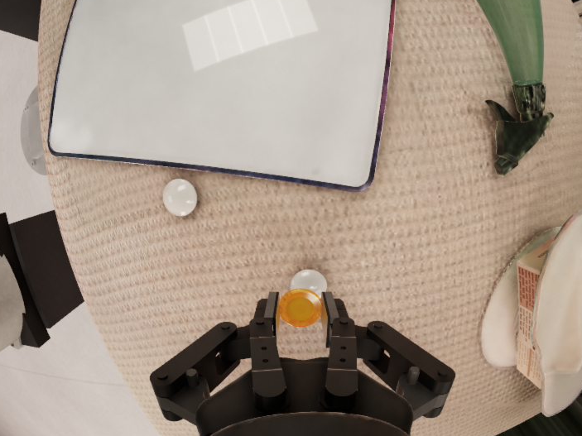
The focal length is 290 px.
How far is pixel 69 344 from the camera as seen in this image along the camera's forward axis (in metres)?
1.154

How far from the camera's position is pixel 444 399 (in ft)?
0.325

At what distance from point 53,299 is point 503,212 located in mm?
520

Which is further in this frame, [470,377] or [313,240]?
[470,377]

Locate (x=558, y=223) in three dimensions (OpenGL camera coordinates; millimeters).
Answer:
(277, -7, -215)

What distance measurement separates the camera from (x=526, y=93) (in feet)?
0.547

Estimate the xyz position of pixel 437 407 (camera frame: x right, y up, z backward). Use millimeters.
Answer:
(65, -85, -100)

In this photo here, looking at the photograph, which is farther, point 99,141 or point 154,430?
point 154,430

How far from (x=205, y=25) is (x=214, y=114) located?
0.247ft

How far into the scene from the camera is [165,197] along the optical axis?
0.213m

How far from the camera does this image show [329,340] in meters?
0.162

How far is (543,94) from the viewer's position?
0.160 m

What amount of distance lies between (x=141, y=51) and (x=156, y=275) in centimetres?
19.2

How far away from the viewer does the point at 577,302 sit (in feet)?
0.493

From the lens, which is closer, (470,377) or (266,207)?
(266,207)

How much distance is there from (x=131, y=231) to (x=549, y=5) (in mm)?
481

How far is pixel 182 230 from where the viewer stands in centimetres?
22.7
